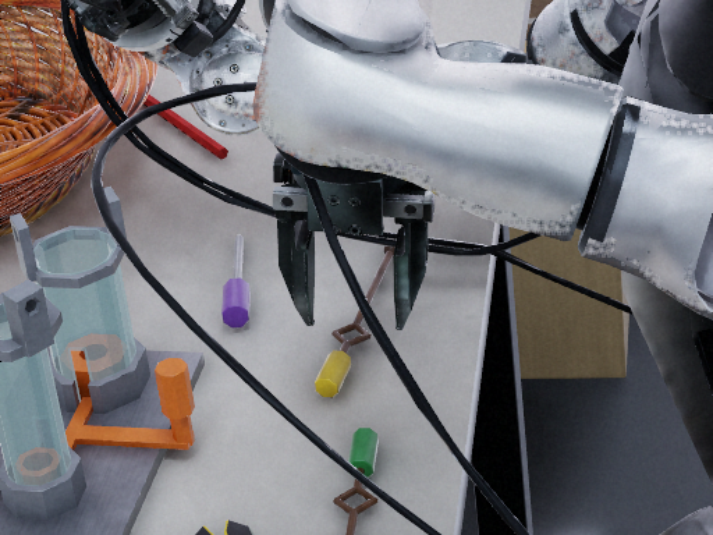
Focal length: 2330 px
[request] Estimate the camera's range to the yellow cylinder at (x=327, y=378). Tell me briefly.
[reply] It's 1.26 m away.
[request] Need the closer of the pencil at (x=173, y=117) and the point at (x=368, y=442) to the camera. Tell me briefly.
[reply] It looks like the point at (x=368, y=442) is nearer.
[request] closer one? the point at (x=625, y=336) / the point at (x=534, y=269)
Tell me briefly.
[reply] The point at (x=534, y=269) is closer to the camera.
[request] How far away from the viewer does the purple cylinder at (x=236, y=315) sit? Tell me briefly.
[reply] 1.32 m.
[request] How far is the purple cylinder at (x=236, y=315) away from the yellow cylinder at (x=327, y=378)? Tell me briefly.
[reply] Somewhere around 0.09 m.
